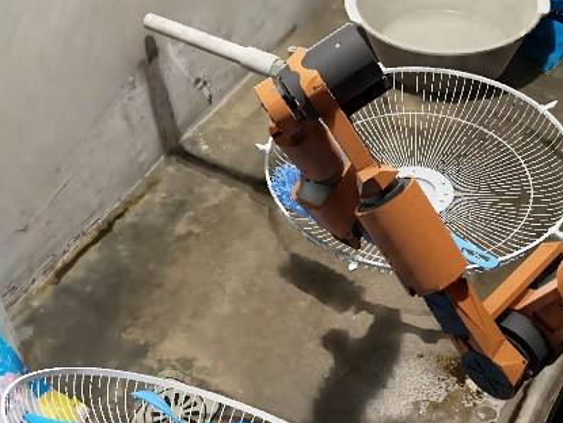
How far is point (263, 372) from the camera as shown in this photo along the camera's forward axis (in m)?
1.088

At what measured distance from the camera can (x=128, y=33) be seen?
46.51 inches

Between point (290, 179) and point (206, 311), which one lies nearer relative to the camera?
point (290, 179)

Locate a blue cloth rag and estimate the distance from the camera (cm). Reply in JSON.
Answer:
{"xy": [537, 46], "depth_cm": 151.6}

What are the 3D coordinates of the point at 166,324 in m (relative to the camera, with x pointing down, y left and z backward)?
(0.147, 0.149, -1.146)

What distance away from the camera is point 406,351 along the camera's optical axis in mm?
1102

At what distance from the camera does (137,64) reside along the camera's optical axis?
4.014 feet

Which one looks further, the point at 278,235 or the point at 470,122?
the point at 470,122

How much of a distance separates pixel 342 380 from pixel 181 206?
0.381 meters

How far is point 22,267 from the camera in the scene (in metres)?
1.154

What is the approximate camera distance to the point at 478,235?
1239 mm

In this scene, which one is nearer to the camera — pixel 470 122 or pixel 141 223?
pixel 141 223

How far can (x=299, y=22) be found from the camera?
5.261 feet

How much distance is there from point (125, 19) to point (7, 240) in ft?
1.072

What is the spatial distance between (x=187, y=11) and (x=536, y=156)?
0.558 meters

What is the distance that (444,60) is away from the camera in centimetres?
138.6

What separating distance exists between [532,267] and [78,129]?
0.613m

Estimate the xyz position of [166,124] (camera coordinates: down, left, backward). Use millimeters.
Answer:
(-132, 174, -1337)
